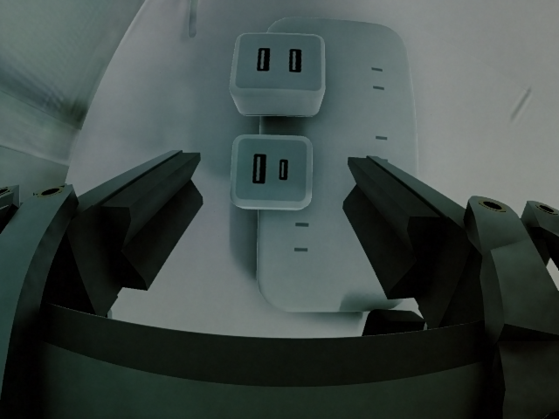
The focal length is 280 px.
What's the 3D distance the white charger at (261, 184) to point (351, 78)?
3 inches
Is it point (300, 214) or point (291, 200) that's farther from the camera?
point (300, 214)
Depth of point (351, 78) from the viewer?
6 inches
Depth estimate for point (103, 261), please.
2 inches
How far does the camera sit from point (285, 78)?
4 inches
